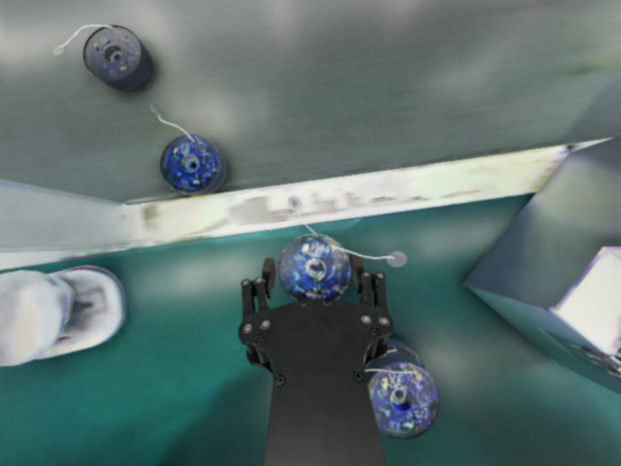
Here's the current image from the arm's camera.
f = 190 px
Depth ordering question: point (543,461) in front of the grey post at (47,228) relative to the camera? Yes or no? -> No.
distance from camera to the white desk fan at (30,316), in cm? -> 16.2 cm.
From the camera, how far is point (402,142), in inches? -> 8.9 in.
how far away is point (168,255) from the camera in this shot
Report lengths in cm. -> 20.9 cm.
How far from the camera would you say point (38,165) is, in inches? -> 8.9 in.
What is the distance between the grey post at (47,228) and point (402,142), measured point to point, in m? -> 0.337 m.
